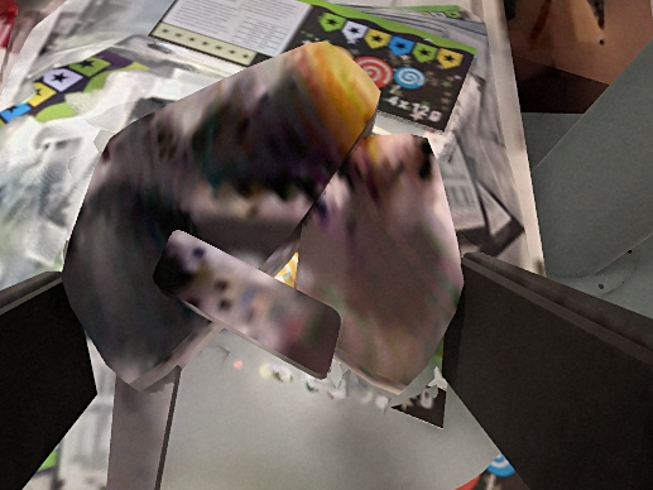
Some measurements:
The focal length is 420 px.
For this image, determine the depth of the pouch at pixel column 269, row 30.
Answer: roughly 27.8 cm
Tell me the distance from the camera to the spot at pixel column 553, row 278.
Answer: roughly 67.4 cm
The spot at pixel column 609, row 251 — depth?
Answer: roughly 60.6 cm
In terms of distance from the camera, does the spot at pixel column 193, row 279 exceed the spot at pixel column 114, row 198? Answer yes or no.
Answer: no
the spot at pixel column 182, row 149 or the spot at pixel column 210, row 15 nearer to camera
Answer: the spot at pixel column 182, row 149
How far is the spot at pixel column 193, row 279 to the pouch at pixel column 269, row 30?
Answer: roughly 25.2 cm
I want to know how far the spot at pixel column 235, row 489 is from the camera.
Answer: roughly 16.7 cm
